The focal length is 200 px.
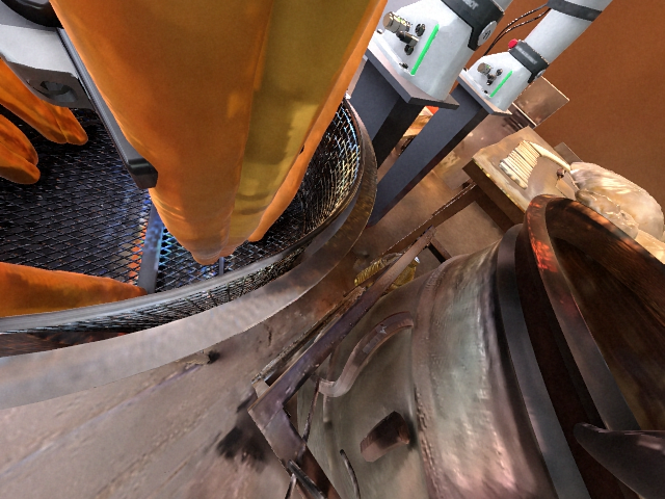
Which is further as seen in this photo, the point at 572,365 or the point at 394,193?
the point at 394,193

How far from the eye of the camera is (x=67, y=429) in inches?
22.38

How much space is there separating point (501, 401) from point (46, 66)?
304mm

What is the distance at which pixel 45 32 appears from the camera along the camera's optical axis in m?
0.053

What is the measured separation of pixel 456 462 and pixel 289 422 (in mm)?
209

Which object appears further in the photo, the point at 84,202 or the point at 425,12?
the point at 425,12

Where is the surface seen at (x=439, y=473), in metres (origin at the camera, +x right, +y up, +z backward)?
(0.105, -0.221, -0.201)

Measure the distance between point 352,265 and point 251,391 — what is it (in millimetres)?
762

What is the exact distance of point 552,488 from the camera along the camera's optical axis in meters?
0.133

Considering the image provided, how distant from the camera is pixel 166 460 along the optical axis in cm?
61.3

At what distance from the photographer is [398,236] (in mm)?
1518

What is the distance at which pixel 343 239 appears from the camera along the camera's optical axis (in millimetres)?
173

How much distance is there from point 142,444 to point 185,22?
100.5cm

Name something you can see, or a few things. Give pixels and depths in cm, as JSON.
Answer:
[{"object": "wire mesh draining basket", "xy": [155, 233], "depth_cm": 27.0}, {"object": "curved metal strip", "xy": [402, 319], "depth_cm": 28.5}]

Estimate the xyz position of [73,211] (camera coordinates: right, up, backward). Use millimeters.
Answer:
(-318, 47, -250)

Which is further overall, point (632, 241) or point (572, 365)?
point (632, 241)

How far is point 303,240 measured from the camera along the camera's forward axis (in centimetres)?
13.7

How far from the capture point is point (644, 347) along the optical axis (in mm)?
299
